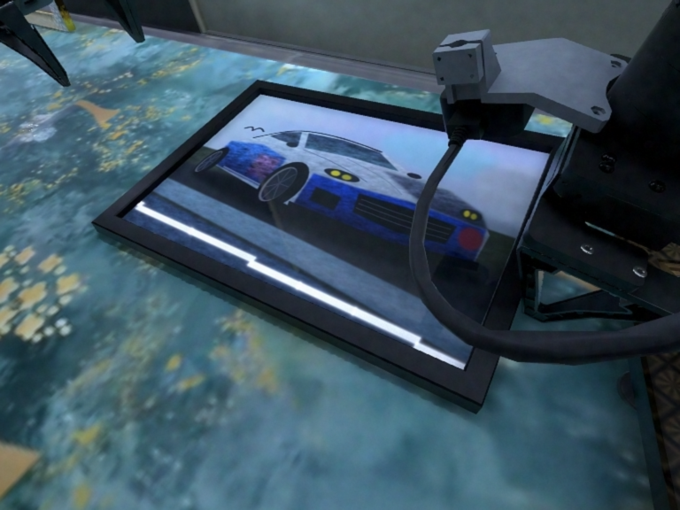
<question>Work out whether the surface at (x=493, y=208) or the surface at (x=419, y=323) is the more distant one. Format: JSON</question>
<answer>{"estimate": "surface at (x=493, y=208)"}</answer>
<question>Work out whether the surface at (x=254, y=88) or the surface at (x=597, y=268) is the more distant one. Format: JSON</question>
<answer>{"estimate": "surface at (x=254, y=88)"}</answer>
<question>Work out whether the surface at (x=623, y=138) or the surface at (x=499, y=294) is the more distant one. Format: JSON</question>
<answer>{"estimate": "surface at (x=499, y=294)"}</answer>
<question>I want to know how far the surface at (x=322, y=212) is from the camera. (Unit: mm) Format: JSON</question>
<answer>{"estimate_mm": 302}</answer>
<question>For the log: distance between the surface at (x=623, y=138) and the surface at (x=499, y=294) (mm)? Format: JSON</question>
<answer>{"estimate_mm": 102}</answer>
<question>Based on this photo, what's the distance between the surface at (x=322, y=212) and the surface at (x=254, y=88) (mm)? Format: JSON</question>
<answer>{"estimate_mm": 201}</answer>
<question>Length of the straight line joining the surface at (x=597, y=268) and the surface at (x=419, y=323) (mm)? Format: JSON</question>
<answer>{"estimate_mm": 103}</answer>
